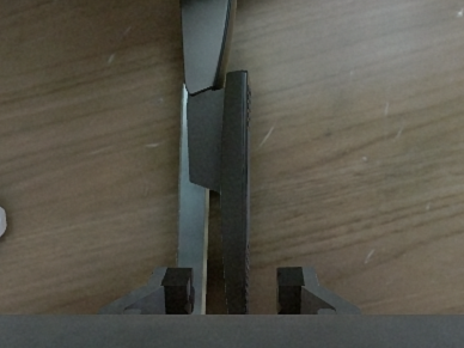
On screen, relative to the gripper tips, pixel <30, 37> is higher.
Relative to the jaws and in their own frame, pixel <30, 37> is 11.8 cm left, 9.3 cm up and 10.5 cm forward.
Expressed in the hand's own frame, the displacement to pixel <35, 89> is 11.6 cm left, 6.5 cm up and 9.8 cm forward.
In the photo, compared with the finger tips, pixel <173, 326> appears lower.
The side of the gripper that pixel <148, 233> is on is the left.
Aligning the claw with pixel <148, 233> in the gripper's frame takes 5.3 cm left and 1.4 cm down.
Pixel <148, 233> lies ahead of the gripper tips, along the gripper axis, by 8.0 cm.
